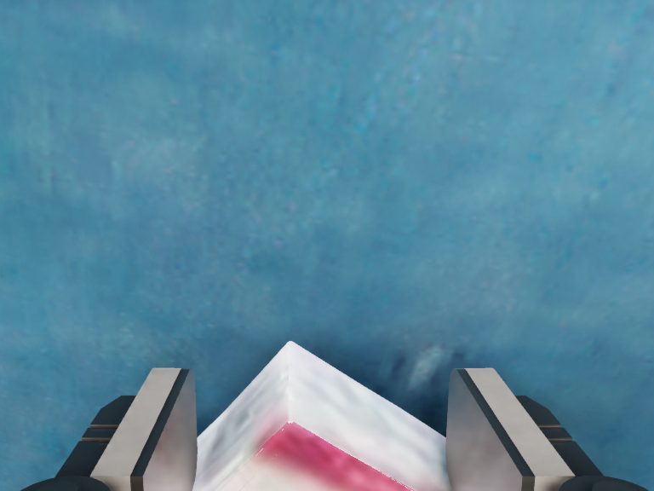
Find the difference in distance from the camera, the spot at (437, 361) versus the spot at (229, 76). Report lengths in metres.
0.038 meters

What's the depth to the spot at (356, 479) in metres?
0.112 meters

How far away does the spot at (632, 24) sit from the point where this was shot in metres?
0.102 meters

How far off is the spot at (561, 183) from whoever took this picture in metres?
0.118 meters

